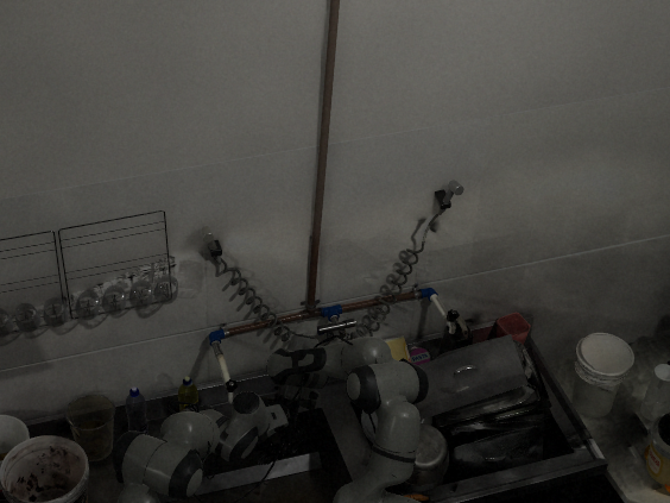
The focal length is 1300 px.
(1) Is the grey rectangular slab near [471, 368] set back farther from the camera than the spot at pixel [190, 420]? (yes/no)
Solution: Yes.
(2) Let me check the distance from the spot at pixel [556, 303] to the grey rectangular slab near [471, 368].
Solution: About 0.57 metres apart.
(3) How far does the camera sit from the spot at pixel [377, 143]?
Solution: The camera is 3.56 metres from the spot at pixel [377, 143].
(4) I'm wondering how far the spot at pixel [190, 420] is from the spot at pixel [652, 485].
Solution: The distance is about 1.70 metres.
